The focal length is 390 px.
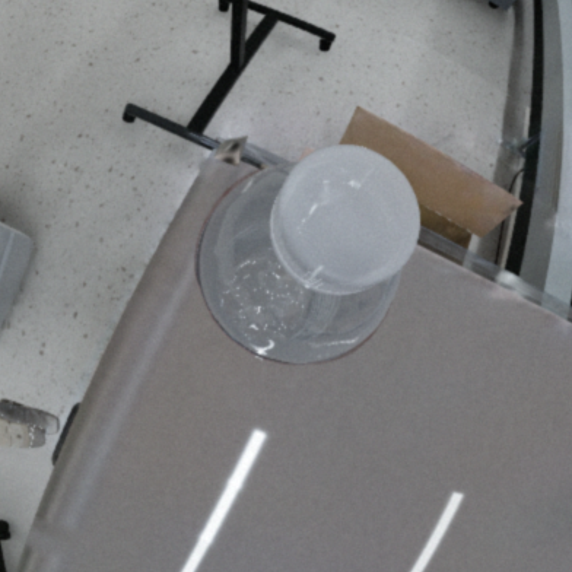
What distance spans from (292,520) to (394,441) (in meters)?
0.091

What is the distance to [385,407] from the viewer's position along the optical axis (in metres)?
0.266

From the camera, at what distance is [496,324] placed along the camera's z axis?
0.285 meters

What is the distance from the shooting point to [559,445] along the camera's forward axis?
281 mm

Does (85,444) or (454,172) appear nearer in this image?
(85,444)

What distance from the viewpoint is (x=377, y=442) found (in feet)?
0.860

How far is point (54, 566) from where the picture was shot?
217 millimetres

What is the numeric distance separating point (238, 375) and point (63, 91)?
1.370 metres

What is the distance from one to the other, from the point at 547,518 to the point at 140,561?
34.4 centimetres

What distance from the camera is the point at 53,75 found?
1125 mm

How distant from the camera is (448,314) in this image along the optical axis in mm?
281

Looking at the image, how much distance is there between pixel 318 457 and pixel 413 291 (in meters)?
0.136

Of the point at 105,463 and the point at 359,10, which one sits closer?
the point at 105,463

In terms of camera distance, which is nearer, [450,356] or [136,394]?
[136,394]

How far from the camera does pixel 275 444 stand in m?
0.253

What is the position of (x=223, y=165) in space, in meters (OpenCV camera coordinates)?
(-0.045, -0.086, 0.271)

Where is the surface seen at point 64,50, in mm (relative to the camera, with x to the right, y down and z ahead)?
(-861, -861, 1141)

